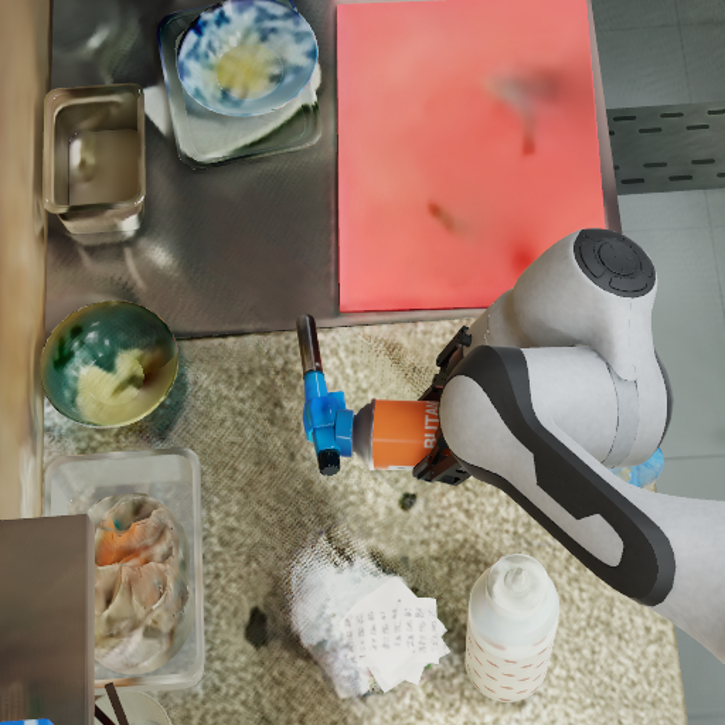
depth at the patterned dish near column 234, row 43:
189 centimeters
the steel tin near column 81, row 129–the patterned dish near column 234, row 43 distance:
20 centimeters
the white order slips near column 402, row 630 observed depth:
150 centimeters
